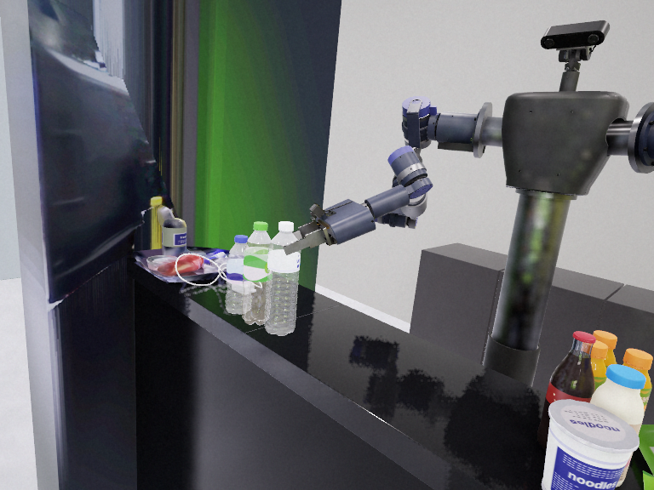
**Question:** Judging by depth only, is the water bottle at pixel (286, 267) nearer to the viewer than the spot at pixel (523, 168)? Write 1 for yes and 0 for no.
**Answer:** 1

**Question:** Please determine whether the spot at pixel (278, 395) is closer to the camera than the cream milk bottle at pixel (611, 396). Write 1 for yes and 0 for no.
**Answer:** 0

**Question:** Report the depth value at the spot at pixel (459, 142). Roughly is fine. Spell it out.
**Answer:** One hundred thirty-seven centimetres

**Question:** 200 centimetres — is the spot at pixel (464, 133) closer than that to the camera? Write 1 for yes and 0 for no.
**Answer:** 1

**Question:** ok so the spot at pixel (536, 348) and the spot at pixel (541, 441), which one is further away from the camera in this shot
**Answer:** The spot at pixel (536, 348)

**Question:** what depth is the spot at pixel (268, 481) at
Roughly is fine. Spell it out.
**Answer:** Ninety-two centimetres

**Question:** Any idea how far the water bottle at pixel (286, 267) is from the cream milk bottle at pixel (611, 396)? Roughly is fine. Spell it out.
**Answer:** Fifty-six centimetres

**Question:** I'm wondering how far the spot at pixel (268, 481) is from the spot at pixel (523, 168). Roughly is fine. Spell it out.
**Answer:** One hundred five centimetres

